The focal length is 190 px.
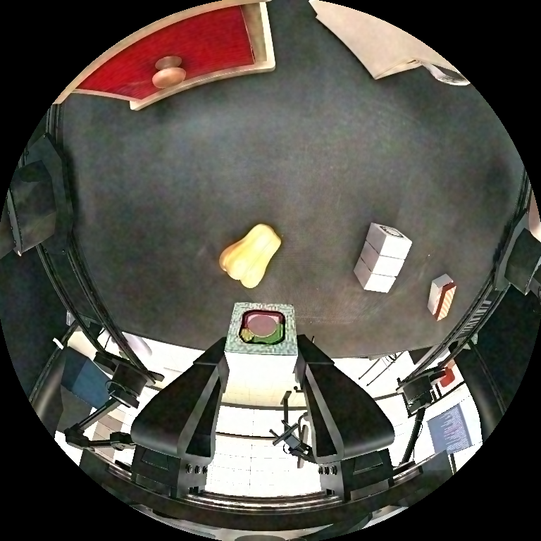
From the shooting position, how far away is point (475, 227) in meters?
0.170

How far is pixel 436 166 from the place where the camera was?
0.451 feet

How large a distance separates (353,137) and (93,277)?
439mm

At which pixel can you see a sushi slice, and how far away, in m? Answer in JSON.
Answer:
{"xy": [380, 281], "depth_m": 0.183}

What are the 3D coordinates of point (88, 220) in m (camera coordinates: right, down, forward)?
(-0.268, -0.074, 0.179)

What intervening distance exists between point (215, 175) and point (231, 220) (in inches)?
1.97

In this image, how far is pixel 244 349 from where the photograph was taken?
8.8 cm

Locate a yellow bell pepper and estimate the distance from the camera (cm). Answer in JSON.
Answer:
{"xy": [262, 247], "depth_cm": 16.9}

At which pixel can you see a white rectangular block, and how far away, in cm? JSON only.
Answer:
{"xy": [439, 282], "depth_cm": 21.7}

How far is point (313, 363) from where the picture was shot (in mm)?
82

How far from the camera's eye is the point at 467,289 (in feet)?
0.794

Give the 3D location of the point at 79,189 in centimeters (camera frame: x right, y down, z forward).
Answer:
(-27.3, -11.5, 15.2)

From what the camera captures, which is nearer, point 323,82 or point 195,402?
point 195,402

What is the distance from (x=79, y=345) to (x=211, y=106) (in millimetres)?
1111

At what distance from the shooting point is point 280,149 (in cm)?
14.9

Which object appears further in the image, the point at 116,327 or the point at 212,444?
the point at 116,327

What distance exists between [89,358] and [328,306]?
118.2cm

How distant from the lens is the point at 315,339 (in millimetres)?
299

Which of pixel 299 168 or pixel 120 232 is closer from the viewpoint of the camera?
pixel 299 168

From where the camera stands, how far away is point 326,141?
5.61 inches
